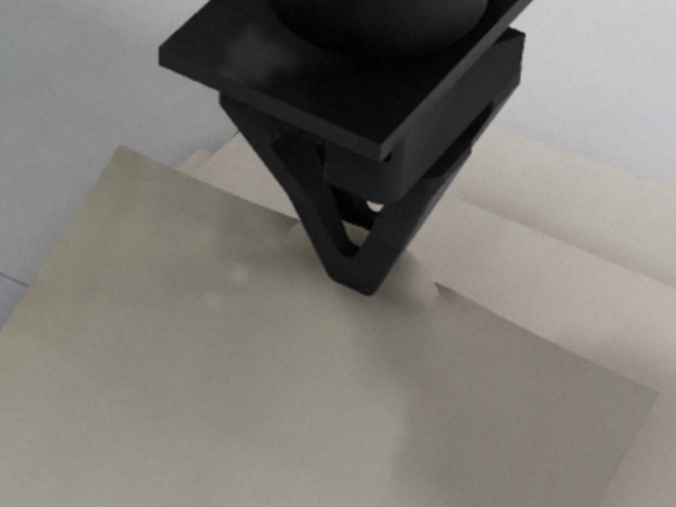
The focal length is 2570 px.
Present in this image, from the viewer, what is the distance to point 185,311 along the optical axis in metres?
0.737

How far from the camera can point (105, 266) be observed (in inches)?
29.50

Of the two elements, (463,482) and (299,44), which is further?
(463,482)

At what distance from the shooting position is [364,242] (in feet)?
2.298

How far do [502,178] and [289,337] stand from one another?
146 millimetres

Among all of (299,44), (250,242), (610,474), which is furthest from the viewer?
(250,242)

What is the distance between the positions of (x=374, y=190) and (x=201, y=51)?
5.5cm

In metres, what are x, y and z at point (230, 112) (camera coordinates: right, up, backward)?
(-0.028, 0.037, -0.676)

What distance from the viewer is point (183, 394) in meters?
0.727

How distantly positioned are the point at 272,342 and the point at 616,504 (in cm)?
10.8

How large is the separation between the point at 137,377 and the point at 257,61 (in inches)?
5.24

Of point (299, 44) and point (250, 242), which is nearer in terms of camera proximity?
point (299, 44)

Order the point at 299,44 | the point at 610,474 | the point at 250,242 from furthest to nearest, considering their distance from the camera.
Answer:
the point at 250,242 → the point at 610,474 → the point at 299,44

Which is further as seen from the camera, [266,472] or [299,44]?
[266,472]

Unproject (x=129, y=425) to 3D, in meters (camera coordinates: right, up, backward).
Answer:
(-0.059, -0.048, -0.725)

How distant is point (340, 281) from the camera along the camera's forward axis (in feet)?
2.369

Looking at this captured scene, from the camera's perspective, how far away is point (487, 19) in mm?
650

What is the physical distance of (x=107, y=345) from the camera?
0.738 meters

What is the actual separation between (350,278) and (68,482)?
0.319 ft

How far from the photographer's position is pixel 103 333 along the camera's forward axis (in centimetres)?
74.0

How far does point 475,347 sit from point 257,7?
0.123 m

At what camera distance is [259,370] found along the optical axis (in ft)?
2.380

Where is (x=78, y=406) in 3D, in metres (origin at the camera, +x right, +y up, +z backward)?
(-0.074, -0.043, -0.730)
